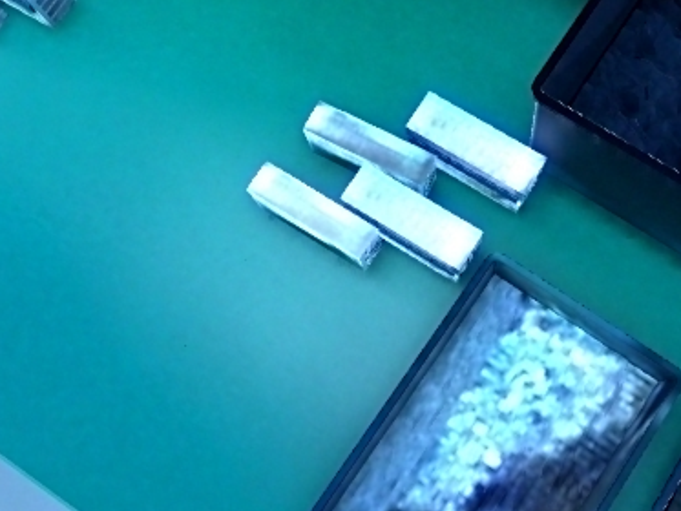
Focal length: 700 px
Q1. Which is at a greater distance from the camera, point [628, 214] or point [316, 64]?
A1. Point [316, 64].

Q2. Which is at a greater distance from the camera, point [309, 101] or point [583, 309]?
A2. Point [309, 101].

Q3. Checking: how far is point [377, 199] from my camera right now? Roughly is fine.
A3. 47 cm.

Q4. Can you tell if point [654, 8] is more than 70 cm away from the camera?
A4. No.

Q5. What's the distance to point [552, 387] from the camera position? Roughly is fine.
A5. 45 cm.

